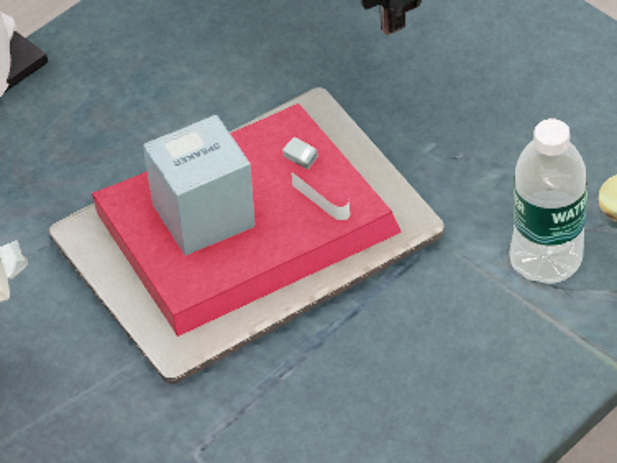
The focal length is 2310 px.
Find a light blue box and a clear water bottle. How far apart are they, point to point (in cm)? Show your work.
Light blue box: at (202, 176), depth ≈ 200.7 cm
Clear water bottle: at (558, 238), depth ≈ 203.9 cm
Offset across the image ≈ 31.5 cm
Depth offset = 203.9 − 200.7 = 3.2 cm
Total distance = √(offset across the image² + depth offset²) = √(31.5² + 3.2²) = 31.7 cm
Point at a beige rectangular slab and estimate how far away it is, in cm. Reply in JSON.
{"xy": [117, 275], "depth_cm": 208.0}
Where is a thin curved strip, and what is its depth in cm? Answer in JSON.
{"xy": [306, 189], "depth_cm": 209.9}
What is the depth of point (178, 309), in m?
2.027
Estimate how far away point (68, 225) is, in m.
2.115
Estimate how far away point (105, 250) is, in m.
2.097
